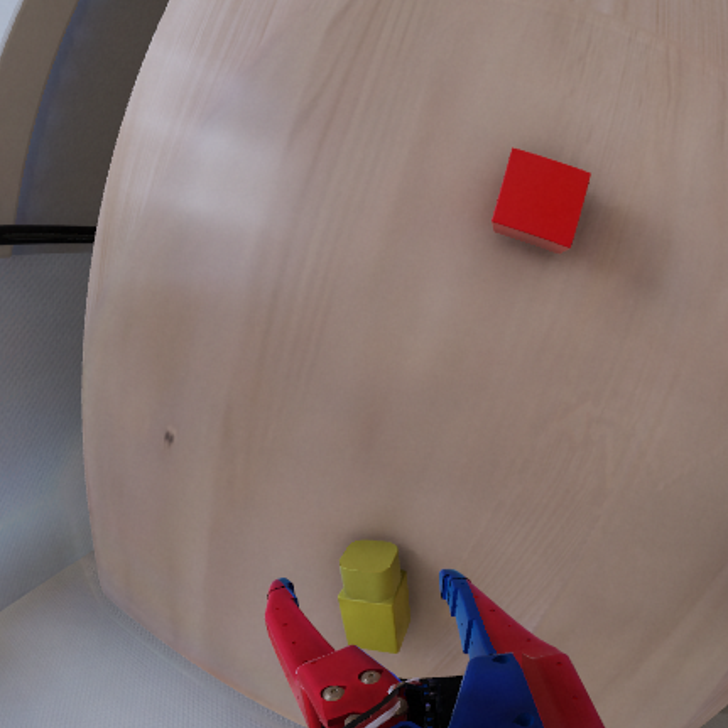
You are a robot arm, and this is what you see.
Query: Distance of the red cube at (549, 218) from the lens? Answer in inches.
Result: Estimated at 5.2 inches.
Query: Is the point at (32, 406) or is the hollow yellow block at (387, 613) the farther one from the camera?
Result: The point at (32, 406) is further away.
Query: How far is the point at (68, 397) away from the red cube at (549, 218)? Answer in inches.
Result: The distance is about 20.2 inches.
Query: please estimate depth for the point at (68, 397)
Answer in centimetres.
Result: The point at (68, 397) sits about 40.9 centimetres away.
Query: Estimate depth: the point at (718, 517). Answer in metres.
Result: I'd estimate 0.149 metres.
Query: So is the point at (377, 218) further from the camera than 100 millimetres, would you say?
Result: Yes.
